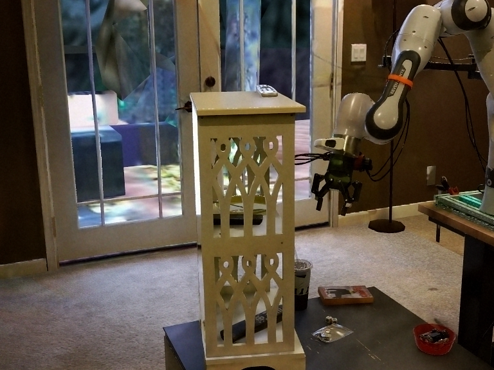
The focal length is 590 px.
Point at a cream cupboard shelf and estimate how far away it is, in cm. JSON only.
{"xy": [283, 349], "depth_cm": 156.6}
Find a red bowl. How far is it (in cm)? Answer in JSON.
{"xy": [425, 347], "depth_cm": 170.3}
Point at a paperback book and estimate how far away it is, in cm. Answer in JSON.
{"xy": [358, 294], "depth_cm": 206.0}
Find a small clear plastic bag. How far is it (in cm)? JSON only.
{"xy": [333, 333], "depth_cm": 180.5}
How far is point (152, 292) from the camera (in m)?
3.065
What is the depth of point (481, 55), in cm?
173.3
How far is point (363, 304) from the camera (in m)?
2.029
